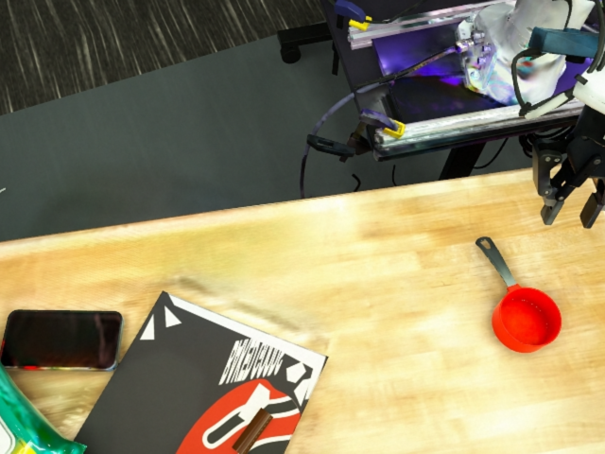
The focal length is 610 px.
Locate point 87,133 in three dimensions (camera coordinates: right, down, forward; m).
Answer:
(-0.709, -0.307, 2.007)

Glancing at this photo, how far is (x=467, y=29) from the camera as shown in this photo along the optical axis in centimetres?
116.4

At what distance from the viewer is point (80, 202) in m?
1.891

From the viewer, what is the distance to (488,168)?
78.25 inches

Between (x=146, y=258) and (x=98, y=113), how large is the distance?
1417 mm

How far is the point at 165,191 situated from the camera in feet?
6.290

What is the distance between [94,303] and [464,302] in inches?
18.11

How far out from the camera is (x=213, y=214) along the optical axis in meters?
0.810

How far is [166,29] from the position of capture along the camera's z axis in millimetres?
2219

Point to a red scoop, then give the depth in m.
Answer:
[527, 327], 0.749 m

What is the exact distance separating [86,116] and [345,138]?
86.9 centimetres

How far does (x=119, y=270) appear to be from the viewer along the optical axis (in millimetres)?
772

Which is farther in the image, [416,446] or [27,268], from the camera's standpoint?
[27,268]

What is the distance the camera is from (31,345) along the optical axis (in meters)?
0.713

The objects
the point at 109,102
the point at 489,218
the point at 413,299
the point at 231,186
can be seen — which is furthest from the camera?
the point at 109,102

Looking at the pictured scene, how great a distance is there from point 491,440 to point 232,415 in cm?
29.4

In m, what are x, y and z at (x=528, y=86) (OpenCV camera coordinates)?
(0.391, -0.243, 1.060)
